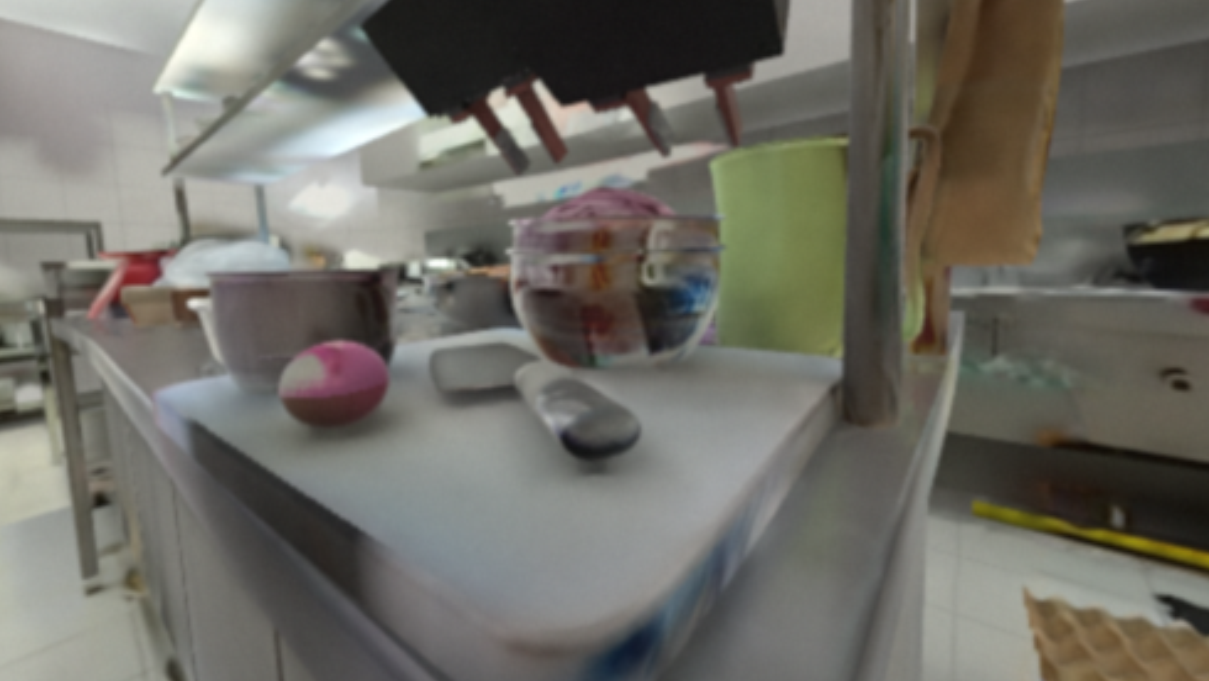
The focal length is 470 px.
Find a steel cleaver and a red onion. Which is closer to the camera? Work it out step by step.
Steel cleaver: at (603, 440), depth ≈ 17.7 cm
Red onion: at (358, 381), depth ≈ 23.0 cm
Comparison: 17.7 < 23.0
Answer: steel cleaver
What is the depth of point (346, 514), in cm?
15.7
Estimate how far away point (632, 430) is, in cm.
18.0
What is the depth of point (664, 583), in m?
0.12
